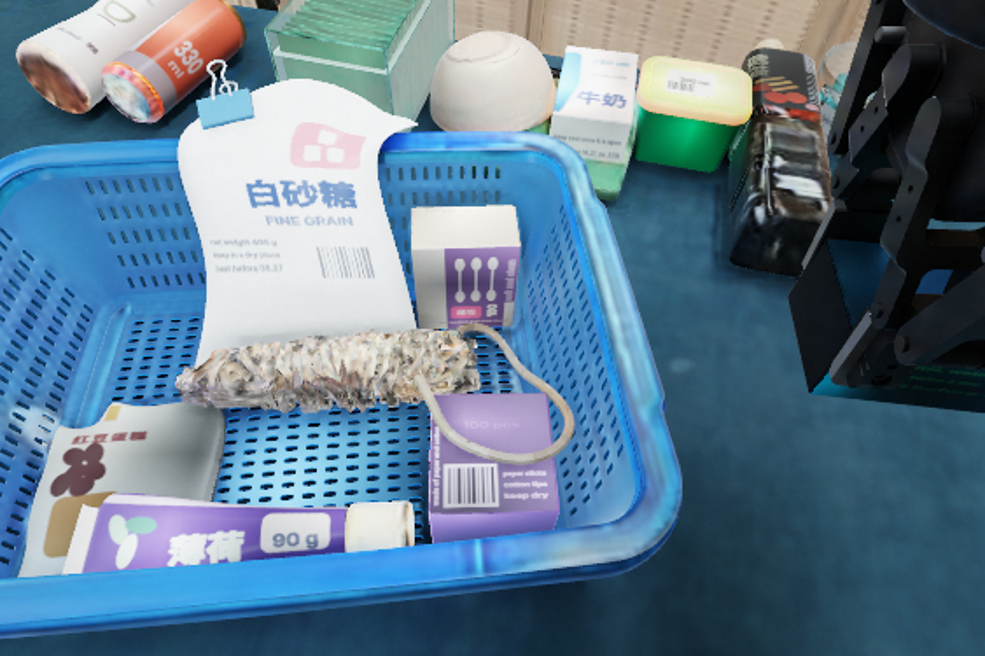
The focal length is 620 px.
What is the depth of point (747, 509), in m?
0.358
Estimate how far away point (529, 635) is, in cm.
31.3
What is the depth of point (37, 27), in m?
0.633
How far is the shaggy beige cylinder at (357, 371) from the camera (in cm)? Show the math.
Actual size ≈ 17.2 cm
Edges: (178, 390), (477, 359)
Size in the image = √((477 − 178)² + (390 − 359)²) = 301 px
Distance from the camera = focal length × actual size ÷ size in the image = 620 × 17.2 ÷ 301 = 35.4 cm
